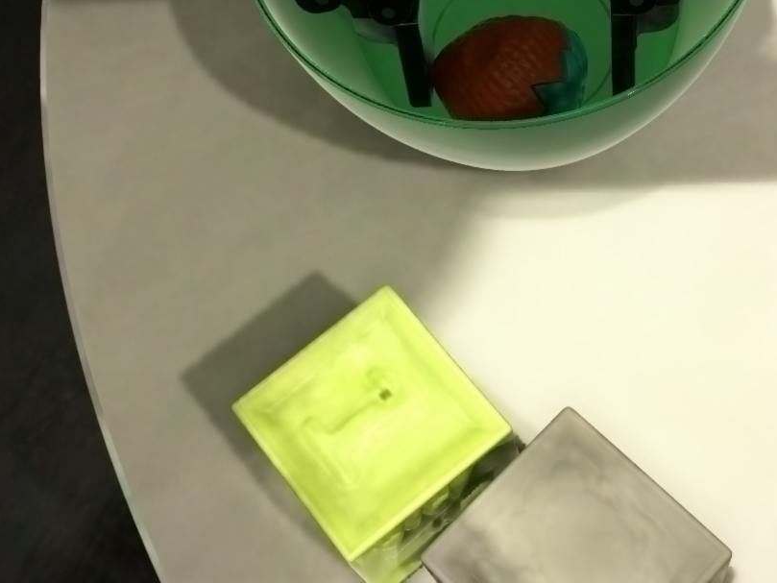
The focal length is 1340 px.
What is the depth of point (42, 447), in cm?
119.8
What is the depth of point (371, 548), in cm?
34.0
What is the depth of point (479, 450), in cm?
33.8
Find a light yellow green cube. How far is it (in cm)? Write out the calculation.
Position in the image: (407, 439)
Endpoints: (302, 503), (466, 375)
Size in pixels = √((466 - 302)² + (503 - 375)²) = 208 px
Actual size ≈ 5.3 cm
Distance from the camera = focal length × actual size / size in pixels = 1340 × 5.3 / 208 = 34.1 cm
